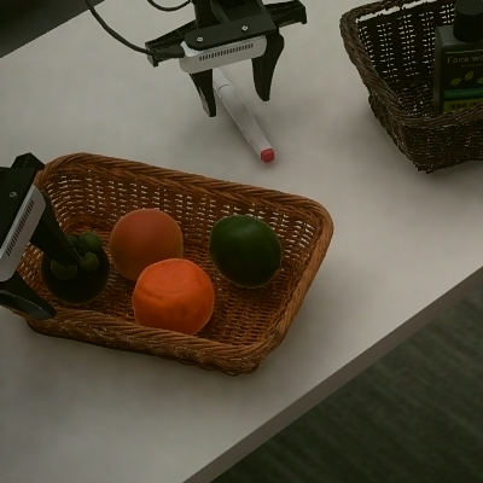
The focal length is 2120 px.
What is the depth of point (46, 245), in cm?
185.3
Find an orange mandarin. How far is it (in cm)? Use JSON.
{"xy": [172, 281], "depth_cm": 188.7}
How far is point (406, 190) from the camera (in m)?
2.087
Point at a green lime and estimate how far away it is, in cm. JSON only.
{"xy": [255, 252], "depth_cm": 191.5}
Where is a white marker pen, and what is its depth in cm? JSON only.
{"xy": [245, 116], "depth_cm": 214.4}
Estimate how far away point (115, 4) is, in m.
2.308
